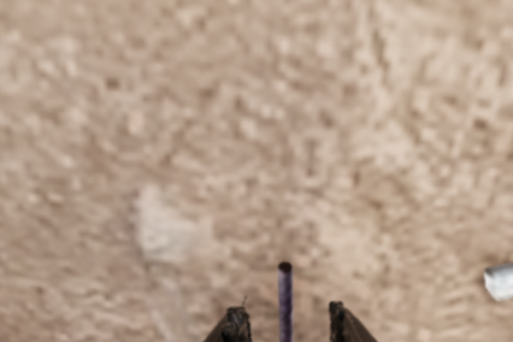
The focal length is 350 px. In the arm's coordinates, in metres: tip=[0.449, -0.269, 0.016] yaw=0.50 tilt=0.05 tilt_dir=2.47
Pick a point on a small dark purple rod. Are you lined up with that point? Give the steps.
Small dark purple rod: pixel (288, 302)
Where the gripper would land: (288, 307)
Gap right in the image ≈ 0.000 m
Gap up in the image ≈ 0.001 m
Image right, in the arm's axes = (cos(yaw), sin(yaw)) = (cos(0.50), sin(0.50)) = (0.878, 0.479)
Image up, in the arm's axes = (-sin(yaw), cos(yaw)) = (-0.479, 0.878)
Move = gap right * image right + gap up * image up = 0.000 * (0.878, 0.479) + 0.001 * (-0.479, 0.878) = (0.000, 0.001) m
Goal = tip + move = (0.449, -0.269) + (0.000, 0.001) = (0.449, -0.268) m
Length of the move = sqrt(0.000^2 + 0.001^2) = 0.001 m
Lined up (within 0.02 m)? 0.001 < 0.02, so yes
